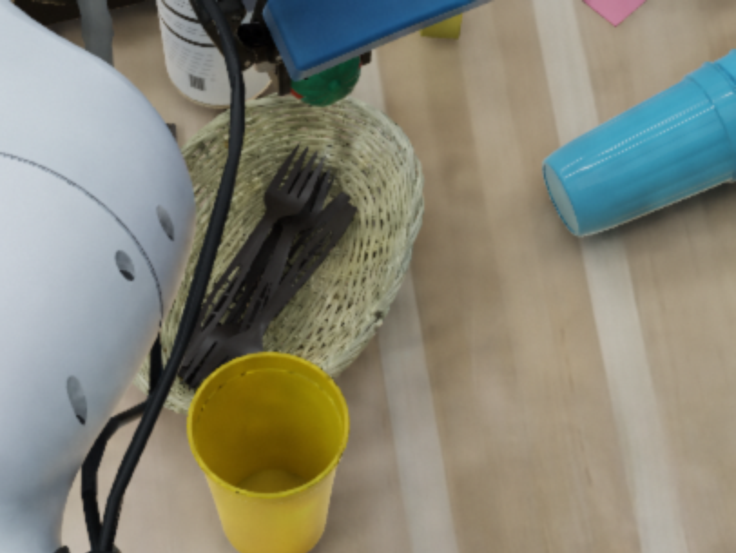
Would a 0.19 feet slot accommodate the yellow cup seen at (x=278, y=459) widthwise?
No
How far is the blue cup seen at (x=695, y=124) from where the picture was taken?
4.5 feet
